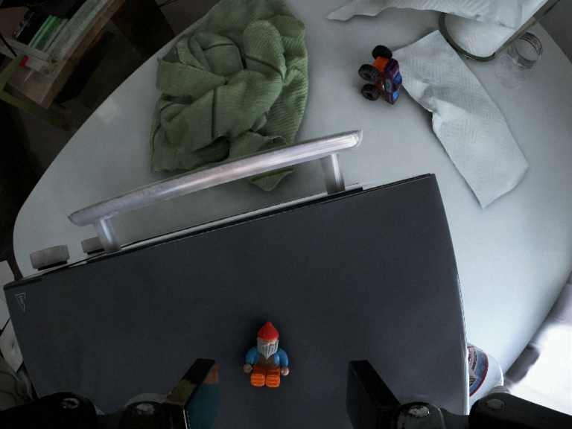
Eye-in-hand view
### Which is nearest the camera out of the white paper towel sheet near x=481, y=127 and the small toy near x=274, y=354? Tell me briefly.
It looks like the small toy is nearer.

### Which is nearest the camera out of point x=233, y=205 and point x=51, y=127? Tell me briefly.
It looks like point x=233, y=205 is nearer.

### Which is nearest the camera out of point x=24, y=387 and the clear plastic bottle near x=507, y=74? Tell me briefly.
It looks like the clear plastic bottle near x=507, y=74 is nearer.

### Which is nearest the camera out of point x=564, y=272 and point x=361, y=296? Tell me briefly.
It looks like point x=361, y=296 is nearer.

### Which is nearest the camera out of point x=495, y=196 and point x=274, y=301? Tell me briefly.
It looks like point x=274, y=301 is nearer.

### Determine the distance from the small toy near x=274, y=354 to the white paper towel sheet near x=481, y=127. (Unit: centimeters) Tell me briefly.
Close to 43.5 cm.

